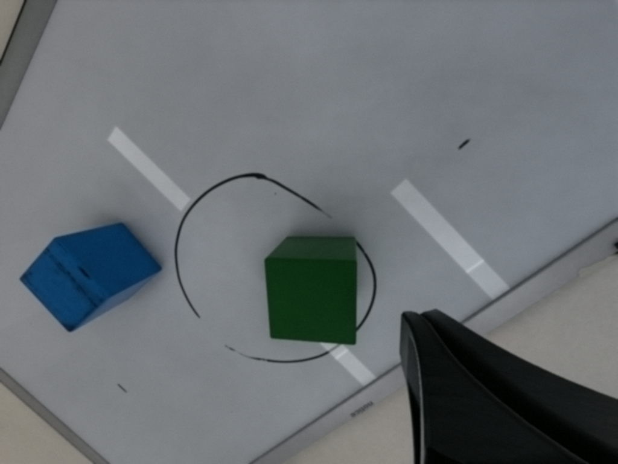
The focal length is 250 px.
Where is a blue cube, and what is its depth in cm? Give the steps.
Pixel: (113, 260)
Endpoints: (58, 236), (118, 305)
Size in pixels = sqrt((118 - 58)^2 + (305 - 236)^2) = 91 px
Physical size: about 6.3 cm
Distance = focal length * physical size / size in pixels = 250 * 6.3 / 91 = 17.3 cm
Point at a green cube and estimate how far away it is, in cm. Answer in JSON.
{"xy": [306, 307], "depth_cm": 13.4}
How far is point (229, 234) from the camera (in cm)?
18.6
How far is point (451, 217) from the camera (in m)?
0.158
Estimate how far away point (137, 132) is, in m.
0.179
